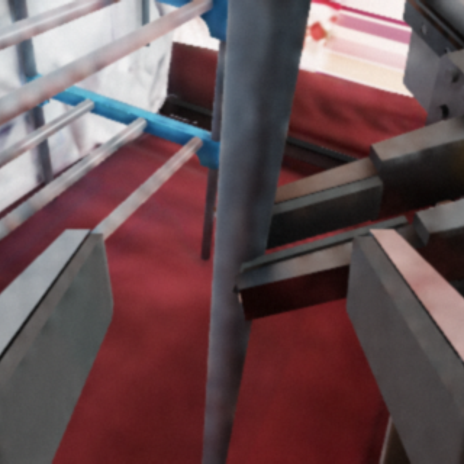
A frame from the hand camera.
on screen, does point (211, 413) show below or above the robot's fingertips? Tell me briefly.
Point (211, 413) appears below the robot's fingertips in the photo.
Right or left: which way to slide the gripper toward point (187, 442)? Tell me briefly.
Left, no doubt.
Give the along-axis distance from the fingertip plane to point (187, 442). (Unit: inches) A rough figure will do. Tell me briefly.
11in along the approach axis.
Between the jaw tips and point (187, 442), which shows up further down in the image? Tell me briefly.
In the image, point (187, 442) appears further down.
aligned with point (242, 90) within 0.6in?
No
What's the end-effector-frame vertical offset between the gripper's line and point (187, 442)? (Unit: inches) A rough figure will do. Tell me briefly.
Shift 13in down to line up.
